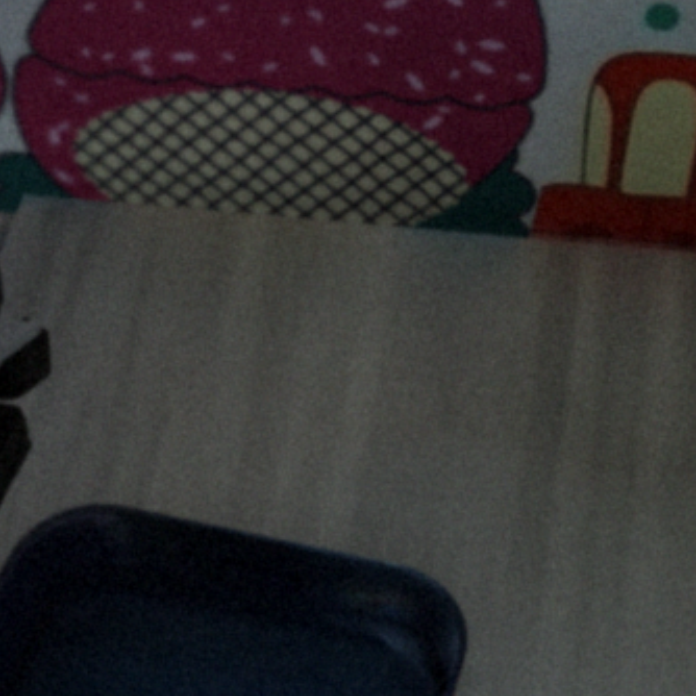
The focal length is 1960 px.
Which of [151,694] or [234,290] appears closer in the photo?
[151,694]

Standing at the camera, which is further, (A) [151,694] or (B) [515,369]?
(B) [515,369]

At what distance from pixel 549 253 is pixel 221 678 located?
0.371 metres

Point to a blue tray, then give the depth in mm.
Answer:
[140,640], 1060 mm

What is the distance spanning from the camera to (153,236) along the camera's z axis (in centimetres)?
127.5

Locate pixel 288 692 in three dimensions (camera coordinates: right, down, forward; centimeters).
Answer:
(-3.2, 18.3, 103.3)

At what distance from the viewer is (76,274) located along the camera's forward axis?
125.5 centimetres

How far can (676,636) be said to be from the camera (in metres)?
1.048

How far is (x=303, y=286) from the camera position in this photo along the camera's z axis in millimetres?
1238

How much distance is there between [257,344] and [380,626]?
0.759 ft

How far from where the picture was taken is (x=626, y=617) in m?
1.058

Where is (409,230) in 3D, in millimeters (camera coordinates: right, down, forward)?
(40, -76, 1268)

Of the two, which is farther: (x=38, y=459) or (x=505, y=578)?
(x=38, y=459)

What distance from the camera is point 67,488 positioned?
113.7cm

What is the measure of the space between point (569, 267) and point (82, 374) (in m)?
0.312

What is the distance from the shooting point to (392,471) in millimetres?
1134

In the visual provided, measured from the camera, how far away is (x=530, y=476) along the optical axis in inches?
44.40

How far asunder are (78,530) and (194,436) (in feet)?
0.414
